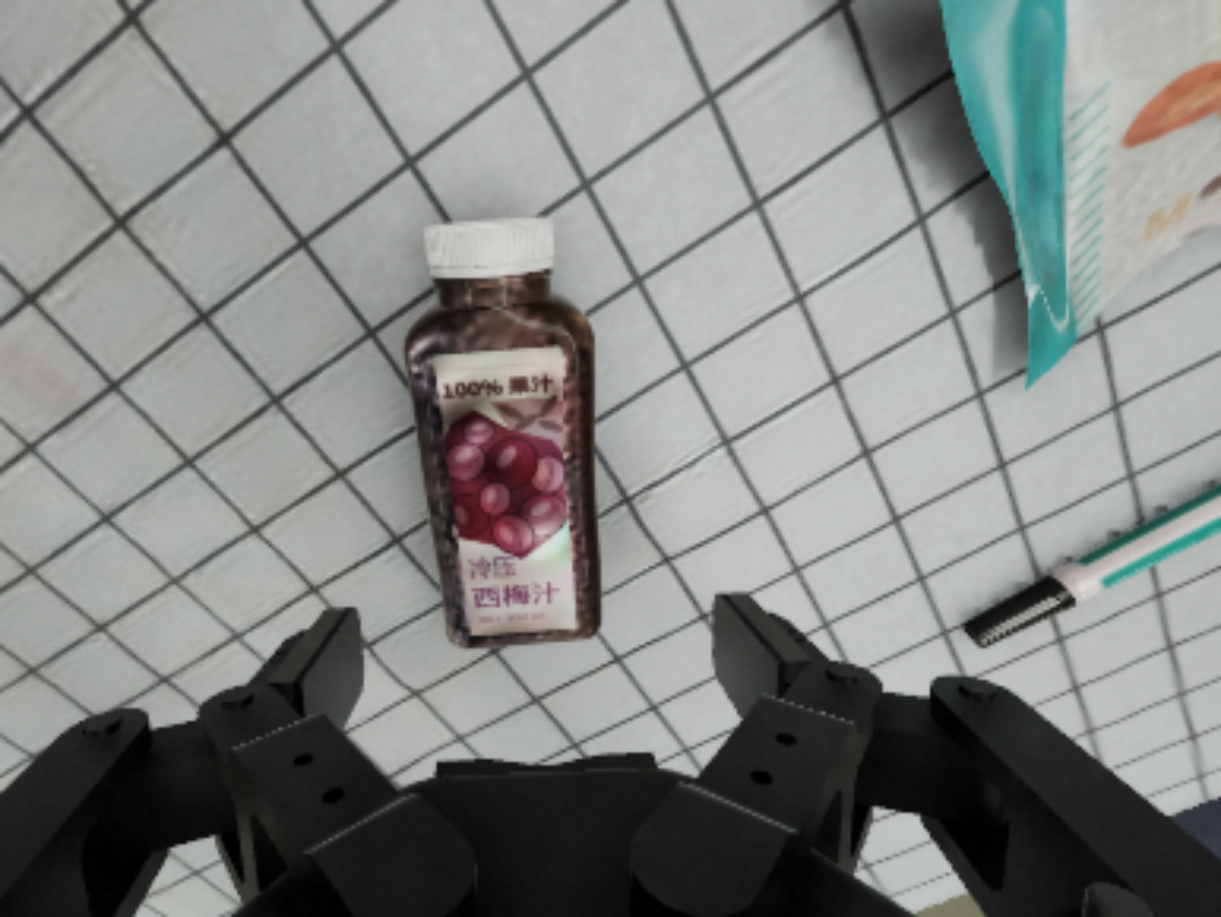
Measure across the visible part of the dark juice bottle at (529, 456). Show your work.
Physical size ≈ 6.1 cm
Endpoints: (420, 465), (594, 451)
Size in the image = √((594 - 420)² + (465 - 451)²) = 175 px
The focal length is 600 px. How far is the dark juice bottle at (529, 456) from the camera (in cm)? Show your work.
Distance = focal length × physical size / size in the image = 600 × 6.1 / 175 = 20.9 cm
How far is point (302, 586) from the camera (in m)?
0.275
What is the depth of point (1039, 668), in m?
0.309
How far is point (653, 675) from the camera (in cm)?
30.3
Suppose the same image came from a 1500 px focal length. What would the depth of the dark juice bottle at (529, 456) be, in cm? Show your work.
Distance = focal length × physical size / size in the image = 1500 × 6.1 / 175 = 52.3 cm
